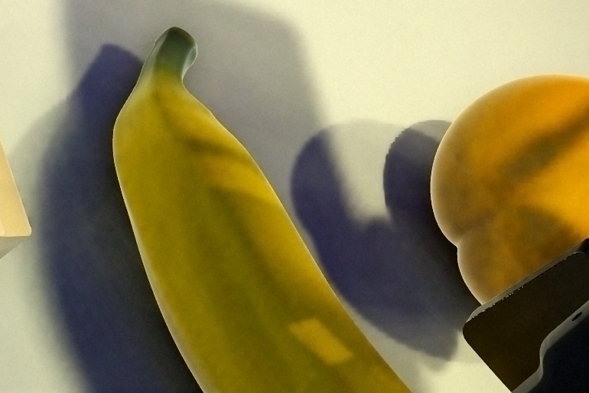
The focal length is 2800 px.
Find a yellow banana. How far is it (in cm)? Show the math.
Position in the image: (226, 306)
Endpoints: (153, 294), (286, 212)
Size in pixels = √((286 − 153)² + (294 − 212)²) = 156 px
Actual size ≈ 3.2 cm
Distance from the camera = focal length × actual size ÷ size in pixels = 2800 × 3.2 ÷ 156 = 57.4 cm
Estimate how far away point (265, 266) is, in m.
0.565
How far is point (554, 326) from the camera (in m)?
0.576
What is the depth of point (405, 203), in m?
0.658
